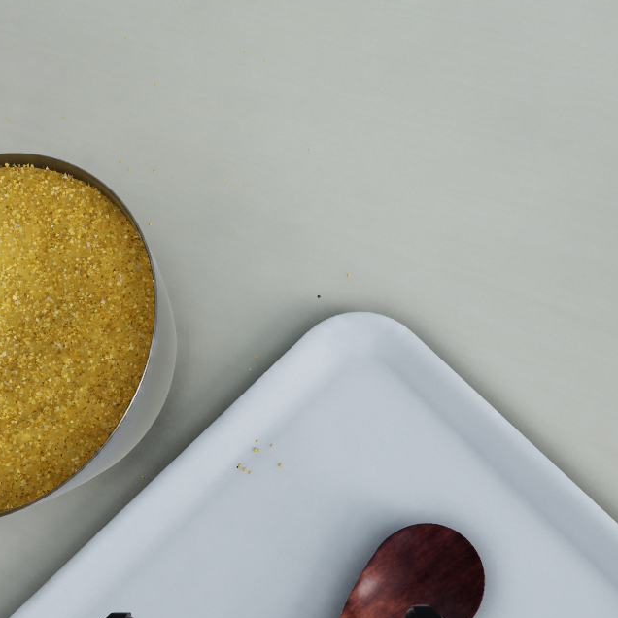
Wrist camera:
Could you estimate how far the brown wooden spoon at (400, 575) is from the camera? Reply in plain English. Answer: I'd estimate 25.7cm.
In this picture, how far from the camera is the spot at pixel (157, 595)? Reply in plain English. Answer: 27.4cm from the camera.
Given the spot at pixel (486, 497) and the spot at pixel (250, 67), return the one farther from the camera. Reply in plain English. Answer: The spot at pixel (250, 67) is further away.
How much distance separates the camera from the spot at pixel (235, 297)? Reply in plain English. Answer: The camera is 31.4cm from the spot at pixel (235, 297).
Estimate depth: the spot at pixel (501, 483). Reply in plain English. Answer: I'd estimate 26.7cm.
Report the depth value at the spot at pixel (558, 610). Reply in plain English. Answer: I'd say 25.0cm.
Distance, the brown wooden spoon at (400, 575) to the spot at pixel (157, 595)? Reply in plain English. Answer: I get 10.6cm.
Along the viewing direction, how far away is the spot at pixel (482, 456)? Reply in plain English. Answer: Roughly 27.0cm.
